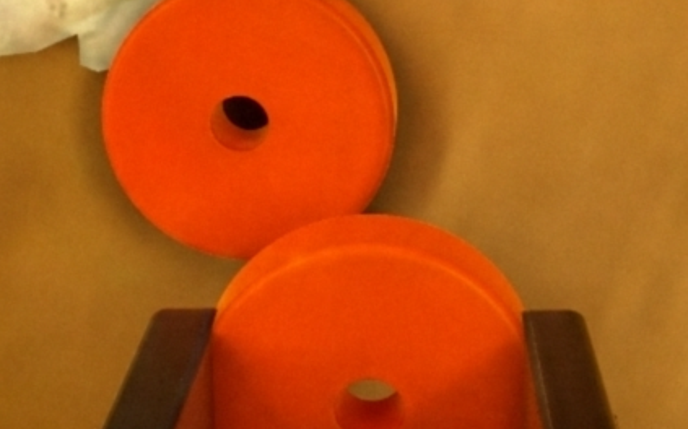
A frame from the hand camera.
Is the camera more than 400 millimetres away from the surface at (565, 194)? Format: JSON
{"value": false}
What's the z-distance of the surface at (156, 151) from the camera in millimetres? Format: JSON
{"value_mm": 193}
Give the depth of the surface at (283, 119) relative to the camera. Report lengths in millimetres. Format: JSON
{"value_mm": 191}
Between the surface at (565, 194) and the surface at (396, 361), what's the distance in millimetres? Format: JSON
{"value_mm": 53}
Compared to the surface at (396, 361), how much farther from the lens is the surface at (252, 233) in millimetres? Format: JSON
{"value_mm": 37}
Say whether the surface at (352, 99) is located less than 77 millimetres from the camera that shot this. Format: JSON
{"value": false}
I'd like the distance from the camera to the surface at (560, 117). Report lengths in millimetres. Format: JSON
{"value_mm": 200}
